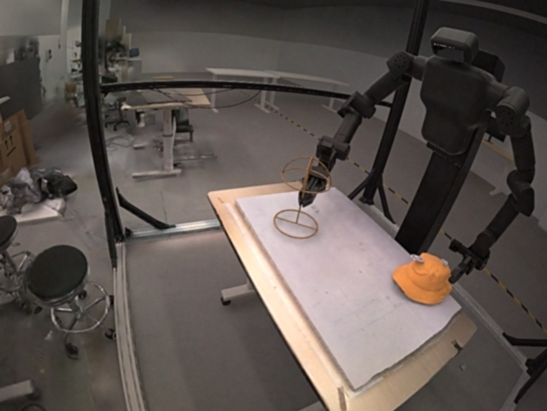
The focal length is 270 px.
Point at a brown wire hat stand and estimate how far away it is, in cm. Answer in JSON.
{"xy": [310, 165], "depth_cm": 81.2}
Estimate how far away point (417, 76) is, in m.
0.817
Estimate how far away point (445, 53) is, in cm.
62.1
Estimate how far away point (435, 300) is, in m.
0.699
